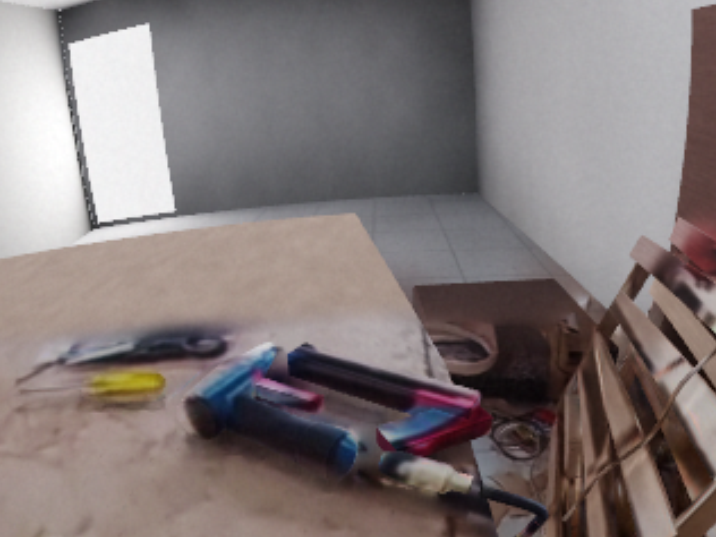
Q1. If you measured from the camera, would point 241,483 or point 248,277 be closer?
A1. point 241,483

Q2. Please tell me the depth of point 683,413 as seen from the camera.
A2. 96.8 cm

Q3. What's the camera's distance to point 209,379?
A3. 41.5 cm

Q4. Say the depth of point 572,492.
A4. 147.7 cm

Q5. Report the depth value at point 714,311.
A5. 103.1 cm

